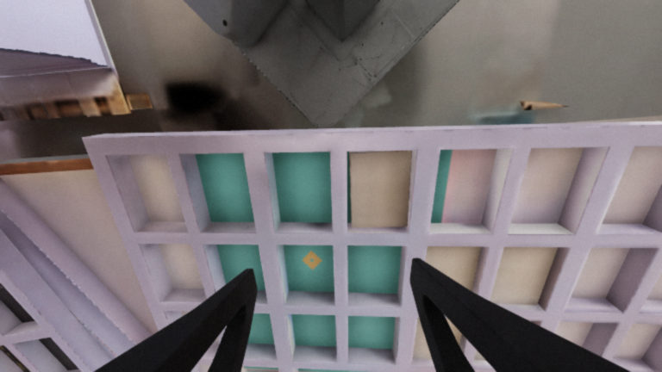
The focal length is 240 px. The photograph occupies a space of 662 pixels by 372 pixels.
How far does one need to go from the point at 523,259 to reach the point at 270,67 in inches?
24.58

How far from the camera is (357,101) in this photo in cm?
61.3

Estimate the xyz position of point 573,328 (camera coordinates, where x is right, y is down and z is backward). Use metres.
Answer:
(0.199, 0.117, -0.196)

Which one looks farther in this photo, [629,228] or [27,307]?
[27,307]

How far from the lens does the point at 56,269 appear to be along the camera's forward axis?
0.209 meters

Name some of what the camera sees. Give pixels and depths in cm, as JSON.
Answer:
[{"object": "beige tile", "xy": [371, 170], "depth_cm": 14.8}]

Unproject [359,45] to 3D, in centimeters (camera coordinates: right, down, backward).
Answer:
(6.7, -33.5, -56.9)

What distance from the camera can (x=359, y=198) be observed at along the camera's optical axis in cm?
15.6

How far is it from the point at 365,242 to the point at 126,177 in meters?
0.170

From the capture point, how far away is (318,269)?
0.191 m

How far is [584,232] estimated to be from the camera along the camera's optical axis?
151 mm

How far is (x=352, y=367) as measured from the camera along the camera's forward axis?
209 mm

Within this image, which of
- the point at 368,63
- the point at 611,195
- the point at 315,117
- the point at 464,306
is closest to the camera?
the point at 464,306

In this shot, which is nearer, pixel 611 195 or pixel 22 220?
pixel 611 195

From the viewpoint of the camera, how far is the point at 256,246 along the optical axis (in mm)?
187

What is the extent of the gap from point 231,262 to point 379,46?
0.576m

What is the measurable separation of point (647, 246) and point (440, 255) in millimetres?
126

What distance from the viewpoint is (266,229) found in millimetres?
164
